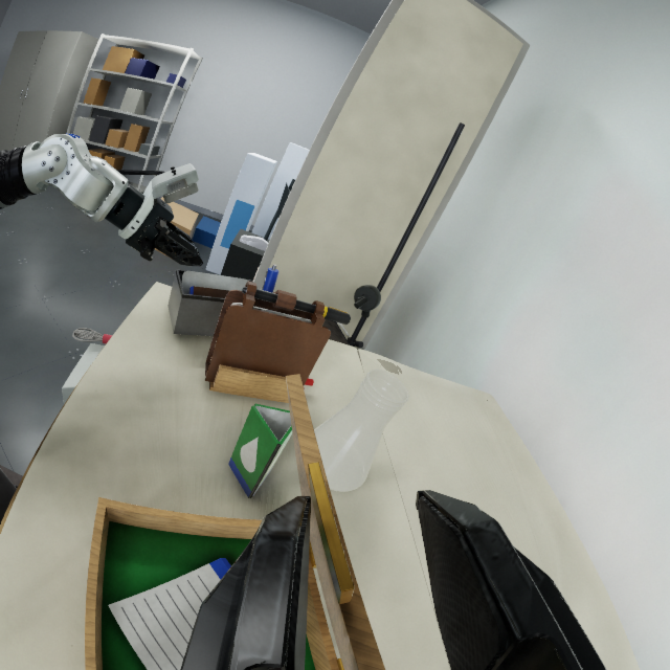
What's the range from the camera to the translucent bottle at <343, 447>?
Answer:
323 millimeters or so.
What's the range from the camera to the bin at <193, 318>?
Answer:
434 millimeters or so.
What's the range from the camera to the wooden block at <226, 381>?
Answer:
378 millimeters or so.
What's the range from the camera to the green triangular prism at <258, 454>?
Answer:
267 millimeters or so.
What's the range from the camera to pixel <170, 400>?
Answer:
338 millimeters or so.
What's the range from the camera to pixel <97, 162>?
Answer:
252 millimeters or so.
